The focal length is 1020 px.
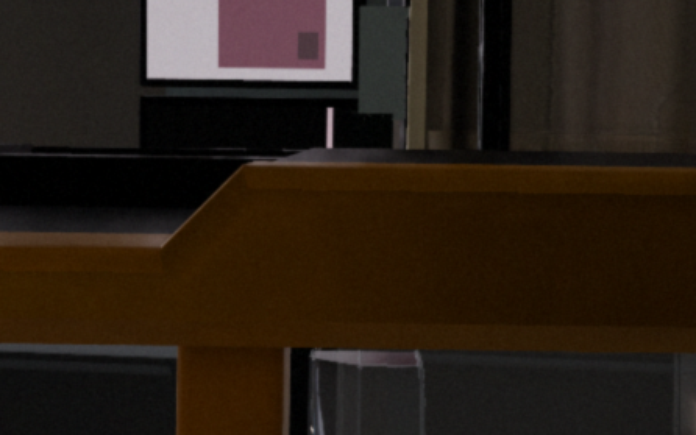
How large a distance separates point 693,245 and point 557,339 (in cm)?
1.6

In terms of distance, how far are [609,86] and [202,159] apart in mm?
1352

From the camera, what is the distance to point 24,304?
0.325 feet

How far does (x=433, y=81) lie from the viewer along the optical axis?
144.4cm

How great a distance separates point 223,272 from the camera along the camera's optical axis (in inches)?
3.87

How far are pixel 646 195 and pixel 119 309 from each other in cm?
5.2

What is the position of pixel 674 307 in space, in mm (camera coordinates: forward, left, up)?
(98, -31, -9)

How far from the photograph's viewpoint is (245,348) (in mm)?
109

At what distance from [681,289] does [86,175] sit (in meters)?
0.095

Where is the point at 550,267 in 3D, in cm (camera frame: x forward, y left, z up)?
(9.8, -1.9, -0.5)

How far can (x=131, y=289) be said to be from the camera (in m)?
0.099

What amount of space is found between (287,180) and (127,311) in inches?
0.78

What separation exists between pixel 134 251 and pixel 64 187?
6.2cm

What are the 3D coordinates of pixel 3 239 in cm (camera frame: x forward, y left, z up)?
(10.6, 3.5, -0.2)

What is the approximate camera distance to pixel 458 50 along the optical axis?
56.74 inches

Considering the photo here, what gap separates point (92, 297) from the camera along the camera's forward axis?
0.099 metres

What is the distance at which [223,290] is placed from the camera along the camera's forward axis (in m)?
0.099

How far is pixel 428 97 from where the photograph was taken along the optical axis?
1.446 meters
